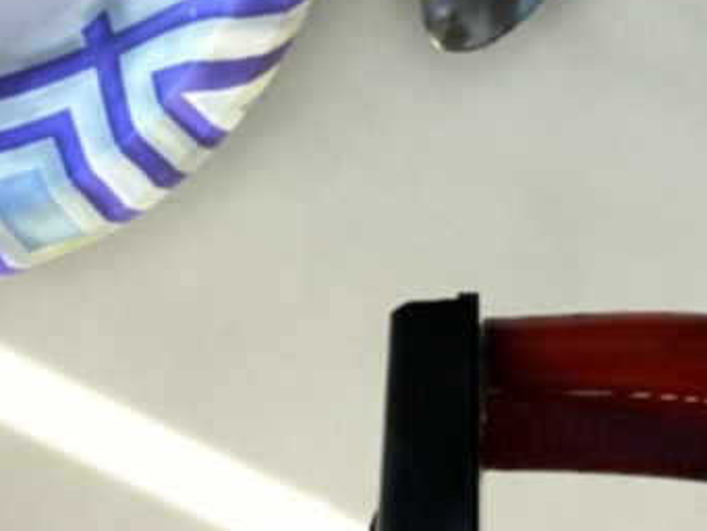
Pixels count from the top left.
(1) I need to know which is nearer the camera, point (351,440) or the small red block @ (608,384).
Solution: the small red block @ (608,384)
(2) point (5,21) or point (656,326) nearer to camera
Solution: point (656,326)
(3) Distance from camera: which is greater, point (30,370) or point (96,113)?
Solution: point (30,370)
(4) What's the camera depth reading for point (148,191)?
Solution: 0.270 m
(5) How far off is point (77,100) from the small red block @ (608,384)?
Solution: 0.168 m
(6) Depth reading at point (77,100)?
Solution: 0.281 m
